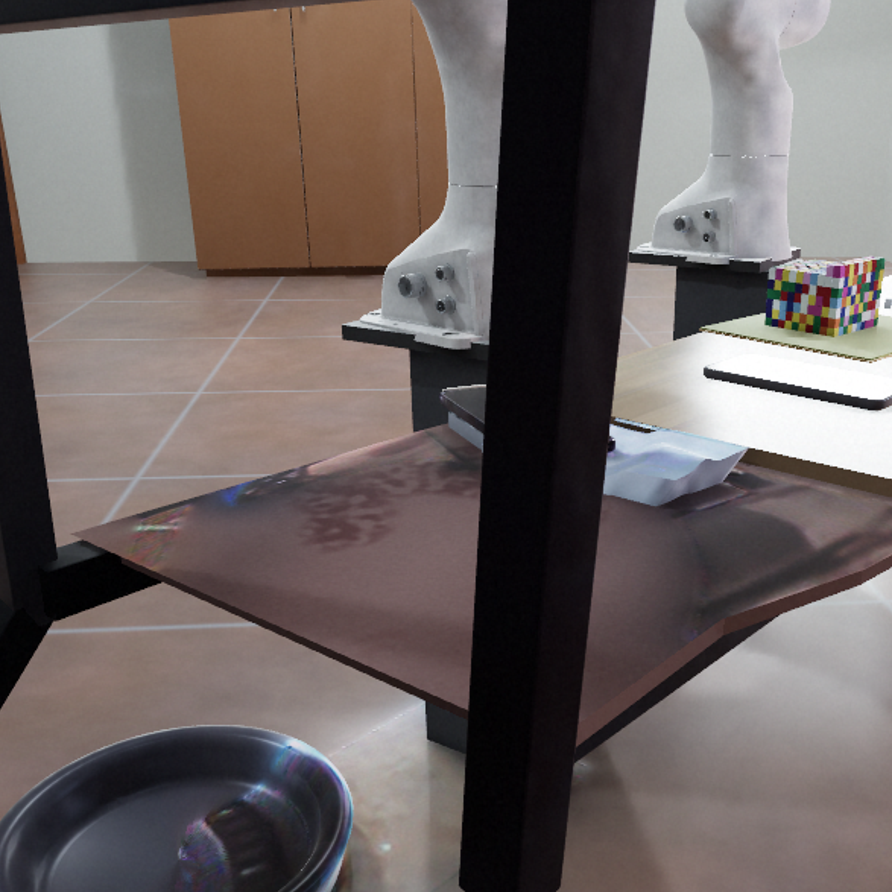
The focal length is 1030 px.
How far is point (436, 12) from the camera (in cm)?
84.5
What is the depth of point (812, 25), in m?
1.403
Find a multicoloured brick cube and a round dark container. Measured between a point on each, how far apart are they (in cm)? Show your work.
Multicoloured brick cube: pixel (841, 306), depth ≈ 98.9 cm
Round dark container: pixel (170, 838), depth ≈ 100.4 cm
Offset across the image ≈ 82.8 cm
Depth offset = 100.4 - 98.9 = 1.5 cm
Distance = √(offset across the image² + depth offset²) = √(82.8² + 1.5²) = 82.8 cm
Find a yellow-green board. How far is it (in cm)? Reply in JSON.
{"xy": [857, 345], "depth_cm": 96.0}
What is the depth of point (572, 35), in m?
0.248
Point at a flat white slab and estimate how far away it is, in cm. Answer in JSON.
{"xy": [841, 385], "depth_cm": 80.7}
